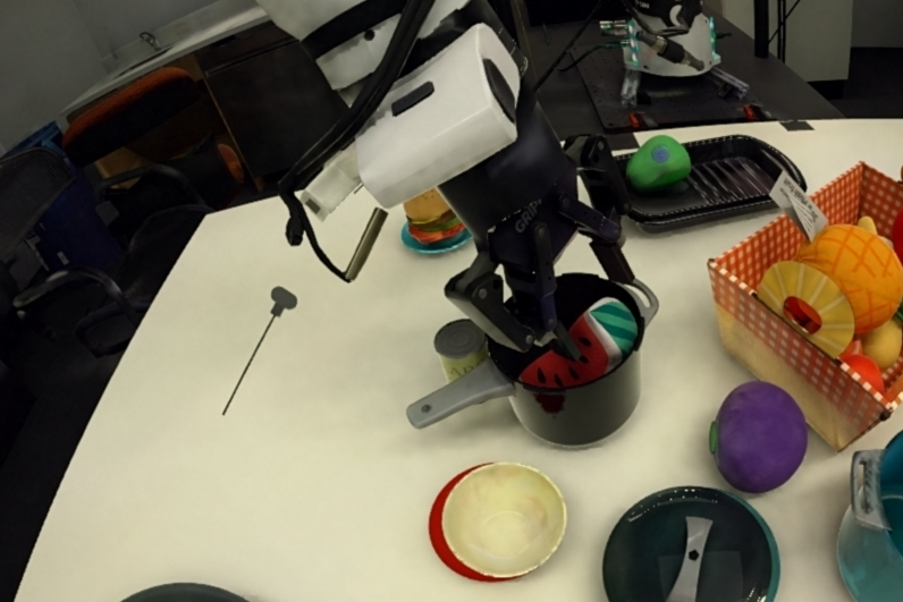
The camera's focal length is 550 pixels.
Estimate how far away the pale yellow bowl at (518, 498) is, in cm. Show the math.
Real size ≈ 8.1 cm
Edge pixels: (461, 561), (547, 476)
Apparent size = √((547 - 461)² + (561 - 476)²) = 121 px
Depth = focal length · real size / apparent size = 550 · 8.1 / 121 = 36.8 cm
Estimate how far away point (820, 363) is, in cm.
29.5
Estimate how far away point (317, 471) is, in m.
0.463
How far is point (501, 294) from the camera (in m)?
0.295
